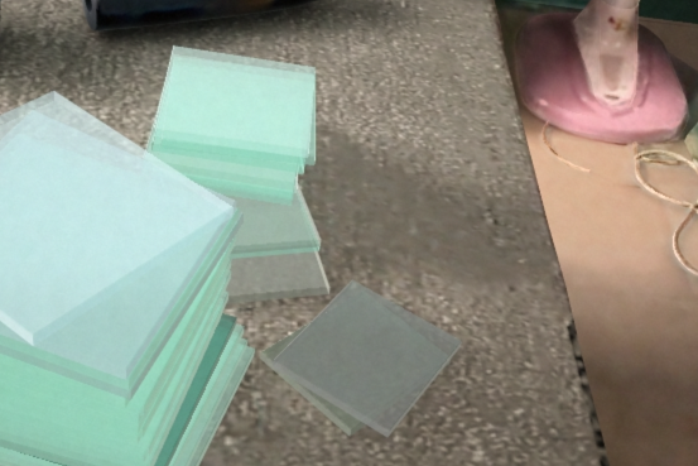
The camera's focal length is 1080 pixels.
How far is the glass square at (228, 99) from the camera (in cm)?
50.4
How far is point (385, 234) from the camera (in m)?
0.557
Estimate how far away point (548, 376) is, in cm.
50.8
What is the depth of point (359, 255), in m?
0.542
